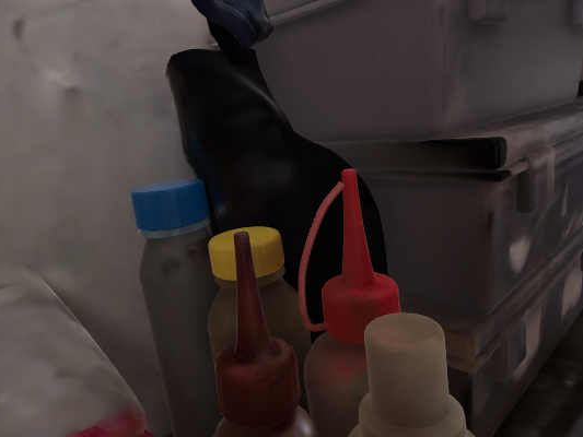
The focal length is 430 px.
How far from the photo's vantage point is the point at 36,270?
8.27 inches

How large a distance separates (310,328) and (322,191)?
0.066 meters

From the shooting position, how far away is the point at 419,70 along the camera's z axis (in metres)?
0.180

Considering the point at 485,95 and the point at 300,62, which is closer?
the point at 485,95

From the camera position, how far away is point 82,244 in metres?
0.224

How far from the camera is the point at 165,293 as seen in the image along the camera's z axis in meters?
0.175

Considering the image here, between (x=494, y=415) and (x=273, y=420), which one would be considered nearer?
(x=273, y=420)

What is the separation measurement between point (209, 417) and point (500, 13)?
0.210 meters

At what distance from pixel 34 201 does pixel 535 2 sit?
0.880 feet

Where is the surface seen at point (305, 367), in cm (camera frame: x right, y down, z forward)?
(0.5, 5.3, 15.4)

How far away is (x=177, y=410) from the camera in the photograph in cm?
19.1

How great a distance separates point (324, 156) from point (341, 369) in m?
0.093

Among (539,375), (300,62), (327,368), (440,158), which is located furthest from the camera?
(539,375)

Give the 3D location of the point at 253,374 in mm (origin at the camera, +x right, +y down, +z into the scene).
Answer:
(-11, 43, 119)

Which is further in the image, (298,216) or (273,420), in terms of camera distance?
(298,216)

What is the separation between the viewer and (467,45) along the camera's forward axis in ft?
0.607

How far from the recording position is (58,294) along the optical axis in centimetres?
21.8

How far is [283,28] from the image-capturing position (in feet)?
0.739

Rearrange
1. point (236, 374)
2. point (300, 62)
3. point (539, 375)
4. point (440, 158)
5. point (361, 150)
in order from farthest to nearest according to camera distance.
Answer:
point (539, 375)
point (300, 62)
point (361, 150)
point (440, 158)
point (236, 374)

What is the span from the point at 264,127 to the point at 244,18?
44 mm

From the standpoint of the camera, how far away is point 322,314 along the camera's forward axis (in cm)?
19.6

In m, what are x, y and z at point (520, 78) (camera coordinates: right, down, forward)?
(0.117, -0.072, 0.228)
